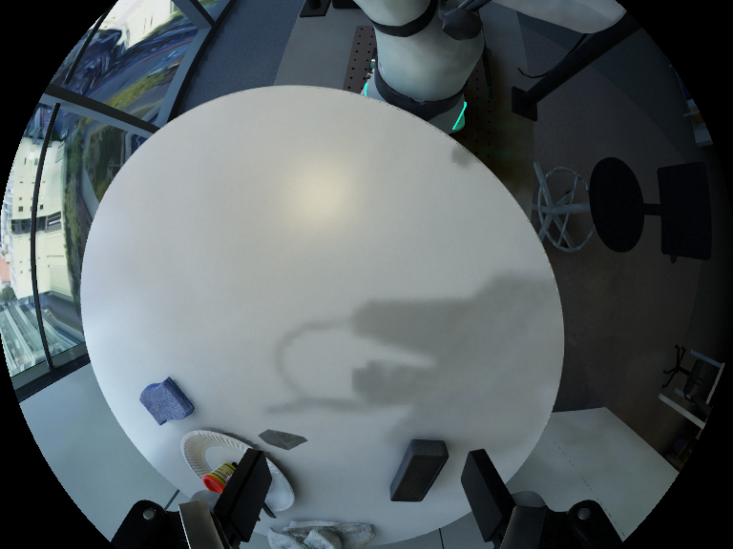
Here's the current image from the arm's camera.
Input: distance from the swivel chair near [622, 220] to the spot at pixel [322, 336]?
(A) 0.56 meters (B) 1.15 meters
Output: (B) 1.15 meters
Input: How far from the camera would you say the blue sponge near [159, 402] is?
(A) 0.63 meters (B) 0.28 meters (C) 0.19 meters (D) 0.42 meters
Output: (B) 0.28 meters
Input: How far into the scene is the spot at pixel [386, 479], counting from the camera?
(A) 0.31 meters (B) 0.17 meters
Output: (A) 0.31 meters
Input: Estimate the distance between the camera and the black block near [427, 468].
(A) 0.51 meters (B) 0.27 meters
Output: (B) 0.27 meters
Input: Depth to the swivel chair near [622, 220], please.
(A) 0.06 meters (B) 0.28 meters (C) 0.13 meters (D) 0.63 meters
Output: (D) 0.63 meters
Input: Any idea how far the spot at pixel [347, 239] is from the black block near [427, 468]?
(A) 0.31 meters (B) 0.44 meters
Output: (A) 0.31 meters
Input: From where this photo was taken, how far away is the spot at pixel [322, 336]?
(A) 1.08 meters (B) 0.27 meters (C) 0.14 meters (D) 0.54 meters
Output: (B) 0.27 meters
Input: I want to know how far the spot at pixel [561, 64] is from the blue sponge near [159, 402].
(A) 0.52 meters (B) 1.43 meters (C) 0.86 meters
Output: (C) 0.86 meters
